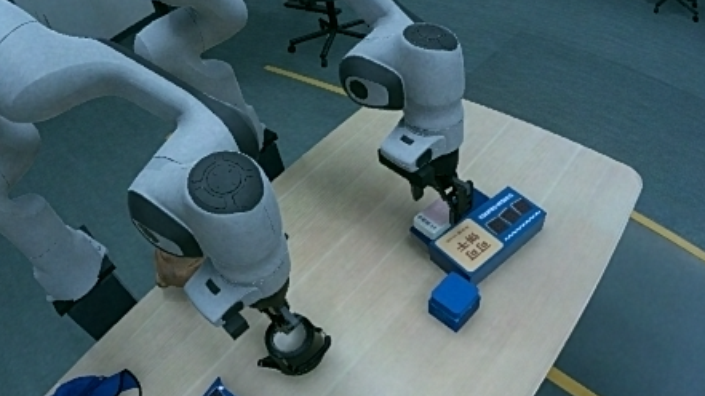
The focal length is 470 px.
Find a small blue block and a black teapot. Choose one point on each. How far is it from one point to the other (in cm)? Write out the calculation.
Small blue block: at (456, 293), depth ≈ 72.0 cm
Black teapot: at (285, 353), depth ≈ 70.6 cm
Gap across the image ≈ 28.2 cm
Depth gap = 72.0 - 70.6 = 1.4 cm
Straight-line distance = √(gap across the image² + depth gap²) = √(28.2² + 1.4²) = 28.2 cm
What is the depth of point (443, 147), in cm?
64.0
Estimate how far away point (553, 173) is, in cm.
92.1
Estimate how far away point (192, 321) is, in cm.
83.4
